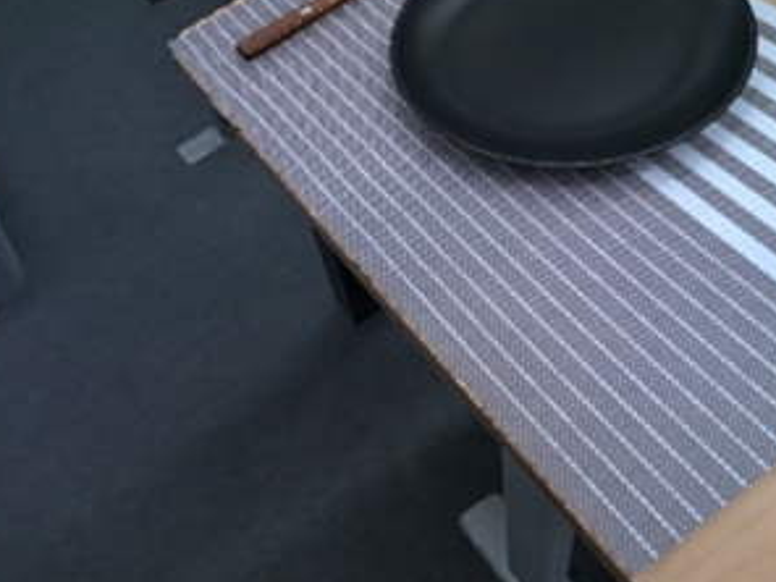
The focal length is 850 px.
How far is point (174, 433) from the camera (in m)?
1.15
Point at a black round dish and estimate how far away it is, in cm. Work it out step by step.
Pixel: (651, 17)
Edges: (388, 45), (756, 45)
Size in pixels = 756 - 388 = 368 px
True size ≈ 21.1 cm
Distance = focal length * true size / size in pixels = 850 * 21.1 / 368 = 48.7 cm
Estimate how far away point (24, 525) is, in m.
1.12
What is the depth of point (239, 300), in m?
1.26
